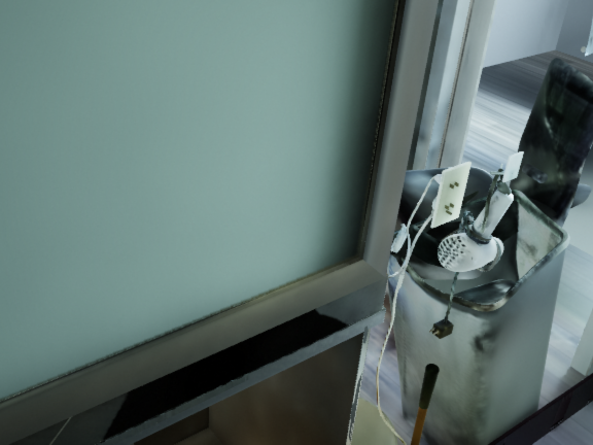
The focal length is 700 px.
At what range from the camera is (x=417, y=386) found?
2075mm

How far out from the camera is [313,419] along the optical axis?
1.50 meters

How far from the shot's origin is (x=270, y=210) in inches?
38.29

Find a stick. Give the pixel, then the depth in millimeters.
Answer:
(416, 437), 1841 millimeters

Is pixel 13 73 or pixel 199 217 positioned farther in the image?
pixel 199 217

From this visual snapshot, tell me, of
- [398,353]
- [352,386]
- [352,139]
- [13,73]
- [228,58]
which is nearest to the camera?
[13,73]

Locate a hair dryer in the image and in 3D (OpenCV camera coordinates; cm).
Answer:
(469, 242), at (34.4, 4.0, 140.2)

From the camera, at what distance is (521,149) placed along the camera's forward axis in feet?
8.26

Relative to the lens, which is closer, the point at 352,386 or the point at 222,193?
the point at 222,193

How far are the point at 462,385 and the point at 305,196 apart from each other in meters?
1.08

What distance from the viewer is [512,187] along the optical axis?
8.507 feet

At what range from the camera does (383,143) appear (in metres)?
1.04

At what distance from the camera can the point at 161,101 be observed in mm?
778

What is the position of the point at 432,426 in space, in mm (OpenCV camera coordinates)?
(404, 606, 2090)

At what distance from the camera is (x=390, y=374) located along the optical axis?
2407mm

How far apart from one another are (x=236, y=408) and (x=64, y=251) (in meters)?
1.12

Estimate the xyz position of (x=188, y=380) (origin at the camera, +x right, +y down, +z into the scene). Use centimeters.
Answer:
(-15.9, 23.4, 103.1)

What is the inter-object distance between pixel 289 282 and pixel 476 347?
34.06 inches

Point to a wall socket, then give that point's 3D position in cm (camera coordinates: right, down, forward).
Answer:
(456, 174), at (27.7, -8.3, 122.1)

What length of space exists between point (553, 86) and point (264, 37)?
5.682ft
